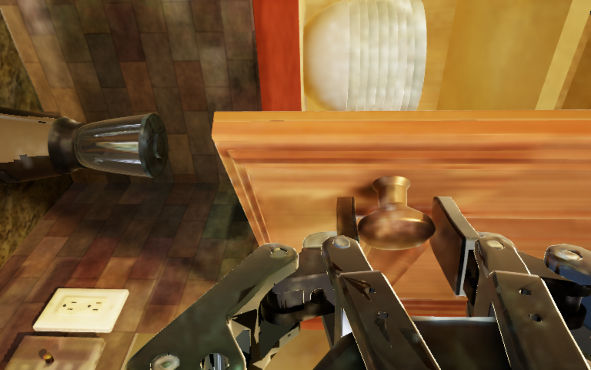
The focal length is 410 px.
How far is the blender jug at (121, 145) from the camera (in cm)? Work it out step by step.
Physical span: about 8.9 cm
Edge pixels: (121, 118), (121, 173)
Span in the image = 173 - 118 = 55 px
Distance = focal length * physical span / span in the image = 410 * 8.9 / 55 = 66.3 cm
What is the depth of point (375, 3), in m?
0.508
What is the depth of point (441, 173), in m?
0.159
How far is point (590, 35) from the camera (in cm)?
68.0
